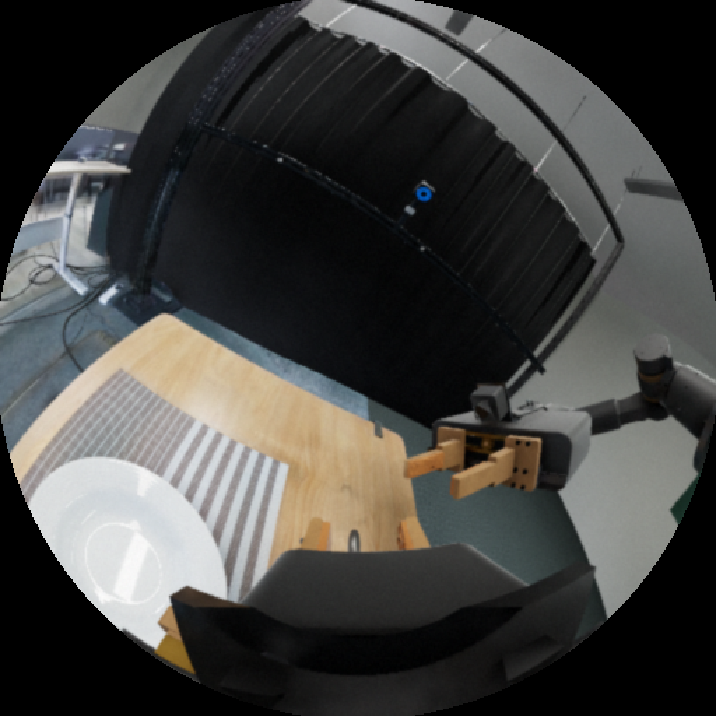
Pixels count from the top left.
the surface at (x=435, y=351) or the surface at (x=353, y=196) nearer camera: The surface at (x=353, y=196)
the surface at (x=151, y=271) or the surface at (x=516, y=283) nearer camera: The surface at (x=151, y=271)
the surface at (x=248, y=251) or the surface at (x=367, y=168) nearer camera: The surface at (x=367, y=168)
viewer distance to the surface at (x=195, y=326): 127 cm
d(the surface at (x=353, y=196), the surface at (x=367, y=168)): 49 cm
